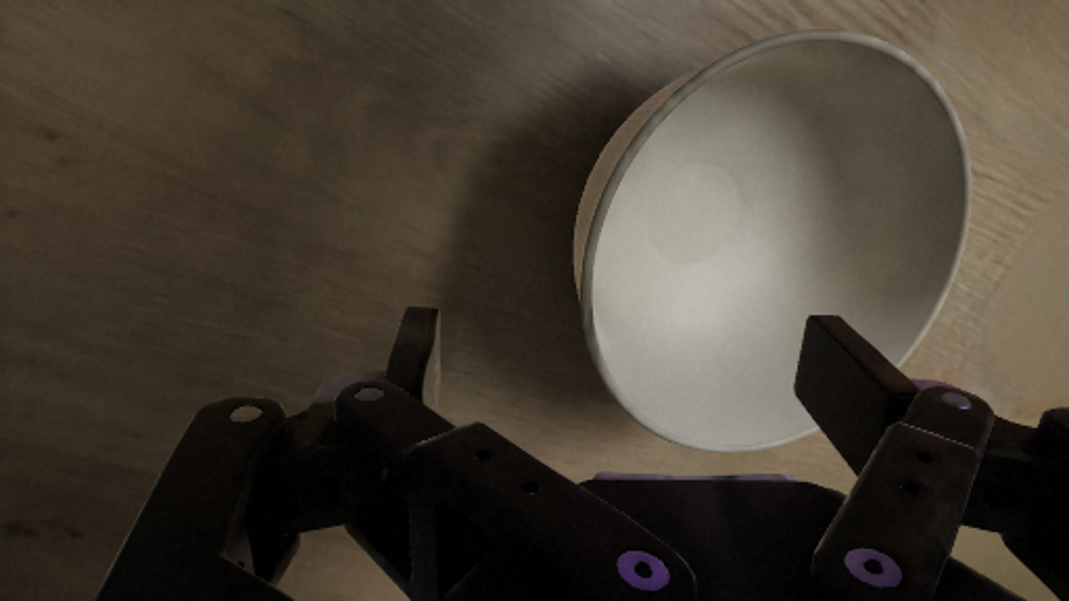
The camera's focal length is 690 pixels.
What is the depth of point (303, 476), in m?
0.109
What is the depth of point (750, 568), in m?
0.084
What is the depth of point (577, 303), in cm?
30.0
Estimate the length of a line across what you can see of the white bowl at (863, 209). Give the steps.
Physical span: about 14.8 cm
Opposite edges: (597, 369), (949, 98)
Span in the image = sqrt((949 - 597)^2 + (369 - 98)^2) = 444 px
